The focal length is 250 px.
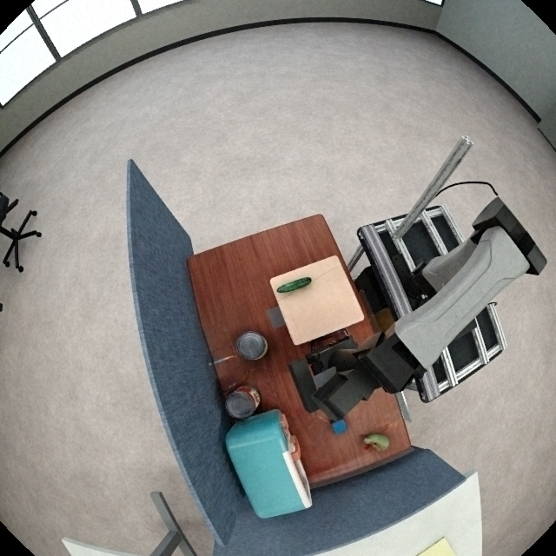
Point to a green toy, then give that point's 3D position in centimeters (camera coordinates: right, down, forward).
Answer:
(375, 440), at (23.0, 38.1, 48.3)

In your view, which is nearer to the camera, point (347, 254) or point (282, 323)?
point (282, 323)

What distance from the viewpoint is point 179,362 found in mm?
410

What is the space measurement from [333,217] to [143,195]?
3.839 ft

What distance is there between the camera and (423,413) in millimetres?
1095

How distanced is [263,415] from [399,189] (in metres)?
1.60

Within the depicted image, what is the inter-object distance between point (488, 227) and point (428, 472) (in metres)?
0.59

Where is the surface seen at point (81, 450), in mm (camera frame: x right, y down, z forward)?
(-1316, 1154, 1055)

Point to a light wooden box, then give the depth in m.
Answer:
[327,303], 0.512 m

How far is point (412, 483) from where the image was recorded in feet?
1.37

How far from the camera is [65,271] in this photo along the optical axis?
1.44 metres

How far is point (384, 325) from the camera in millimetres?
1092

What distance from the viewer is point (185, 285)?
607mm

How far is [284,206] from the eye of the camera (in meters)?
1.49

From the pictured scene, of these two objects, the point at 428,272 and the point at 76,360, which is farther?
the point at 76,360

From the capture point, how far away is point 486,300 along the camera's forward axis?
21.8cm

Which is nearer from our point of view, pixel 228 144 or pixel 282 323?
pixel 282 323

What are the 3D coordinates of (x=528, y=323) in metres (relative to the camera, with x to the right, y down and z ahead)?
(1.812, 0.330, 1.179)

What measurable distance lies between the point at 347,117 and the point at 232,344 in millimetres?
1980
